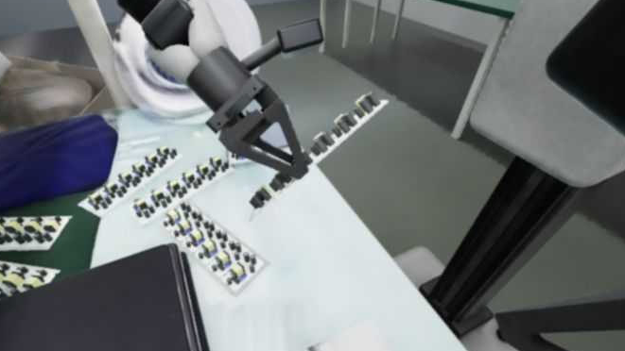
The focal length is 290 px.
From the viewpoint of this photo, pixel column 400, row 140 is 1.956 metres away.
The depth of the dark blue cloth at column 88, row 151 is 0.567 metres.
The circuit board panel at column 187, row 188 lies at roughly 0.495 metres from the camera.
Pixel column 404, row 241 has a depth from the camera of 1.338 metres.
